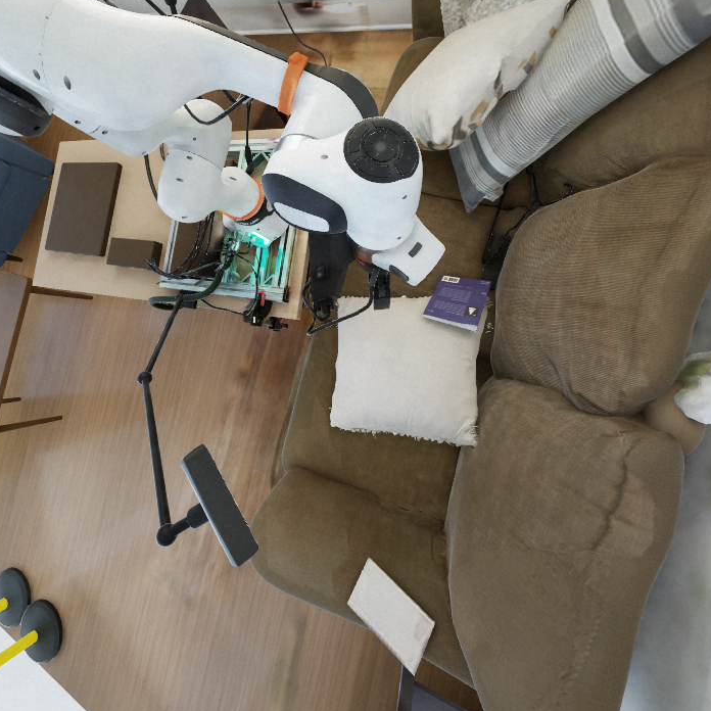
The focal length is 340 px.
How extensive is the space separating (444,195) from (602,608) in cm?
110.0

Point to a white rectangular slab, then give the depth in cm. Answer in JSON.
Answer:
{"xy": [412, 622], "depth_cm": 93.6}

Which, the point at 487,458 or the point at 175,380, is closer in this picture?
the point at 487,458

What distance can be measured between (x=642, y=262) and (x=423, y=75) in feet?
2.460

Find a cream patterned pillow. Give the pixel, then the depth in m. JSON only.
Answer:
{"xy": [426, 101], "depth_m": 0.861}

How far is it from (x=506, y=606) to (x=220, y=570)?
164.7 centimetres

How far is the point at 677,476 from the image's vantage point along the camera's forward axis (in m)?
0.718

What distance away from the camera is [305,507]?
1106 millimetres

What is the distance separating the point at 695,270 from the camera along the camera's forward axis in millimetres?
675

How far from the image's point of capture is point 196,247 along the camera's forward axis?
100.1 centimetres

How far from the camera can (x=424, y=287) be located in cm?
116.8

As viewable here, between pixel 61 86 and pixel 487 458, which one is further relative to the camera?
pixel 487 458

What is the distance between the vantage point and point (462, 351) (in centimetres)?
102.2

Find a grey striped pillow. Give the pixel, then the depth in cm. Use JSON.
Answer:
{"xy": [591, 69], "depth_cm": 71.2}

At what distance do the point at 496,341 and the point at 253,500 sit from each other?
1483mm

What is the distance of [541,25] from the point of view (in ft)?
2.503

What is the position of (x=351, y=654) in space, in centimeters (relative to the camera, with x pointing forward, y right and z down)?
(179.8, -5.0, 130.2)

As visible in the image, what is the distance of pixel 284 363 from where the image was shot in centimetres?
180.9

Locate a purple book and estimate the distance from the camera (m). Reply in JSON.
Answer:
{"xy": [451, 300], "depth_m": 1.054}

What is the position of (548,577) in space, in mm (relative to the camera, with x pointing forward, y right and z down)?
(774, 357, 405)

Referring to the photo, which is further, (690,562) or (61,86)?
(690,562)
